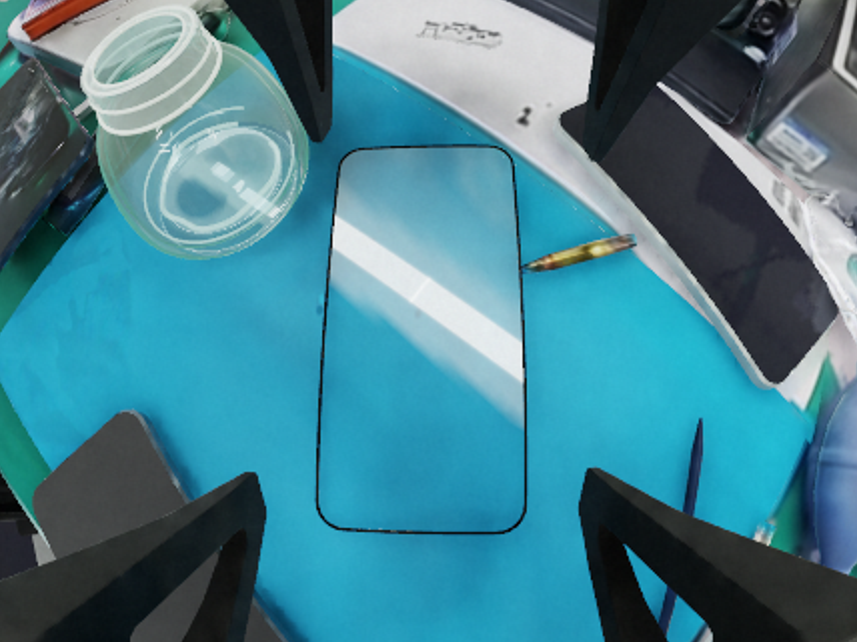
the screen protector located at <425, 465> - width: 7.1 cm
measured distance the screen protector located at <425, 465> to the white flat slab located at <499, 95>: 16.4 cm
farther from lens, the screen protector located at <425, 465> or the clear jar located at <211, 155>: the screen protector
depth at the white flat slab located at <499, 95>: 19.5 cm
